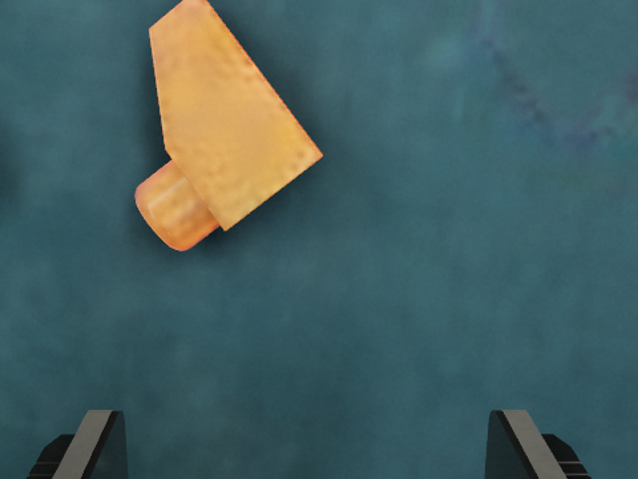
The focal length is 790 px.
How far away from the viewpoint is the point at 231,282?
0.275 m

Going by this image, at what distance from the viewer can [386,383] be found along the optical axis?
279 millimetres

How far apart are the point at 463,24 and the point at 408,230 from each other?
7.1 centimetres

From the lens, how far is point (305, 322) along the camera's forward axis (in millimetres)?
276

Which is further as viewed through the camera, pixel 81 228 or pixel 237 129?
pixel 81 228

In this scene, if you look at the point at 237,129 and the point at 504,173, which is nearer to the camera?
the point at 237,129

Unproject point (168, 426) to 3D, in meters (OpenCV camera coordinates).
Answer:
(-0.054, 0.067, 0.281)

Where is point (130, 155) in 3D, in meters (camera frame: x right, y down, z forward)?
(-0.065, -0.029, 0.270)

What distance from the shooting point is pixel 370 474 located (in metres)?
0.283

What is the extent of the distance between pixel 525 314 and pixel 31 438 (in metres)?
0.181

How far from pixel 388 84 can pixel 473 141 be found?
0.114 feet

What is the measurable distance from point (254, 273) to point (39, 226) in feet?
0.253

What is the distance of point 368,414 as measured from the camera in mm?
280

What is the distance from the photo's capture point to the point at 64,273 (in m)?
0.274

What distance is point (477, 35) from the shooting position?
26.5 cm

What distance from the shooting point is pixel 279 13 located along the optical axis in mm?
264
